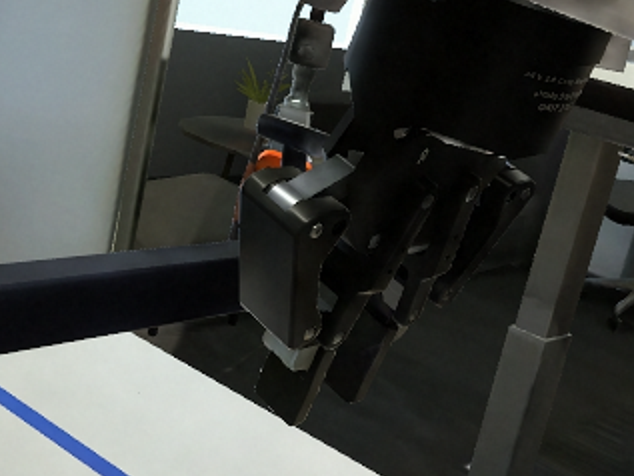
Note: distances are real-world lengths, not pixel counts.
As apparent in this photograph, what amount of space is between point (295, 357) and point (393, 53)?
0.363 ft

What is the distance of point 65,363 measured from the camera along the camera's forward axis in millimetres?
1246

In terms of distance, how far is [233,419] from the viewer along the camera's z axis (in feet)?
3.948

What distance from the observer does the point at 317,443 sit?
1193mm

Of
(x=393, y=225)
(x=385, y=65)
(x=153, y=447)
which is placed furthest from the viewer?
(x=153, y=447)

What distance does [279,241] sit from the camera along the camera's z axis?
1.099 feet

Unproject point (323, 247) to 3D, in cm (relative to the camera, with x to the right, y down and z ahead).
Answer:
(0.2, 0.3, 34.0)

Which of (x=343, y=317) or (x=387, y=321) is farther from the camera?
(x=387, y=321)

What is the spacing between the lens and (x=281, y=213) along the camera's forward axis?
0.330 metres

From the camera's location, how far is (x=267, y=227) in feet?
1.105

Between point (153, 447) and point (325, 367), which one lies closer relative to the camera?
point (325, 367)

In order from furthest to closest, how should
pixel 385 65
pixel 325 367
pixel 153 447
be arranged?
pixel 153 447, pixel 325 367, pixel 385 65

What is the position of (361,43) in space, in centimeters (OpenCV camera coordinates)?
(1.4, -6.0, 34.6)

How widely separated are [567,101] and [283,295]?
0.348 ft

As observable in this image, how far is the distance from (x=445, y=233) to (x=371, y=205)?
0.044 metres

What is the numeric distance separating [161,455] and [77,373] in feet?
0.617

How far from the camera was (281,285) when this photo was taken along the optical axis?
347 mm

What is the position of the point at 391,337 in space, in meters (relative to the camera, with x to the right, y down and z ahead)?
(0.027, 0.037, 0.418)

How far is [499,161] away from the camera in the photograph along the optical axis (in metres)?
0.395

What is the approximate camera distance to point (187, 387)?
1.257 meters

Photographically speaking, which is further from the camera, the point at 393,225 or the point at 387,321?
the point at 387,321

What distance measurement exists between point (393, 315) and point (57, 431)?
0.746 m
